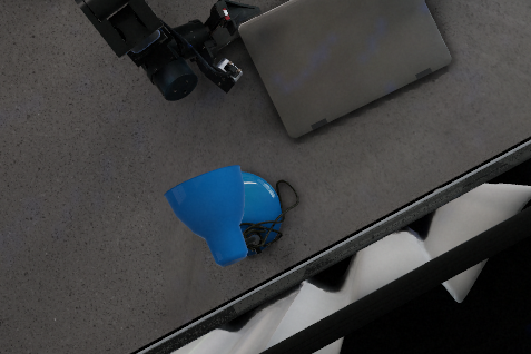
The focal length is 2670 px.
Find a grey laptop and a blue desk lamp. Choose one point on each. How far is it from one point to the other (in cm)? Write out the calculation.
Grey laptop: pixel (304, 48), depth ~ 448.4 cm
Blue desk lamp: pixel (238, 203), depth ~ 414.6 cm
Offset across the image ~ 27.9 cm
Depth offset = 448.4 - 414.6 = 33.8 cm
Distance = sqrt(offset across the image**2 + depth offset**2) = sqrt(27.9**2 + 33.8**2) = 43.8 cm
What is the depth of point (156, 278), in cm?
451.3
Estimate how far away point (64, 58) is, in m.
4.500
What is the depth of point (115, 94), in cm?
450.4
